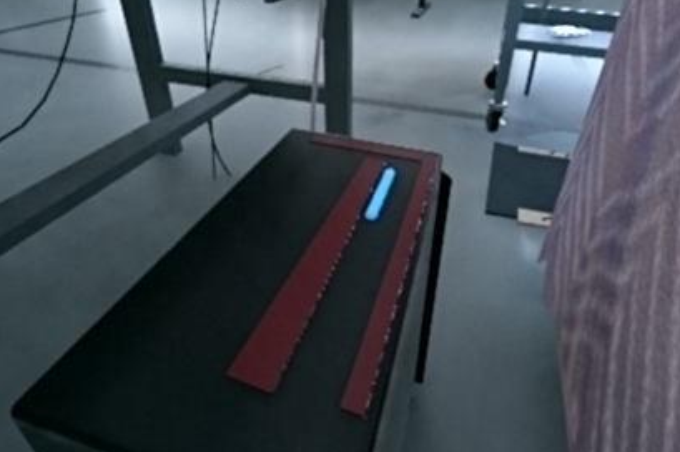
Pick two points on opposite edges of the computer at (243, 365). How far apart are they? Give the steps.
True span ≈ 27.2 cm
Edges: (79, 338), (412, 393)
Span in pixels = √((412 − 79)² + (393 − 338)²) = 338 px
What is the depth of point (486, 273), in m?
1.07
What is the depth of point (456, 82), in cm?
230.9
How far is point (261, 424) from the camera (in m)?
0.25
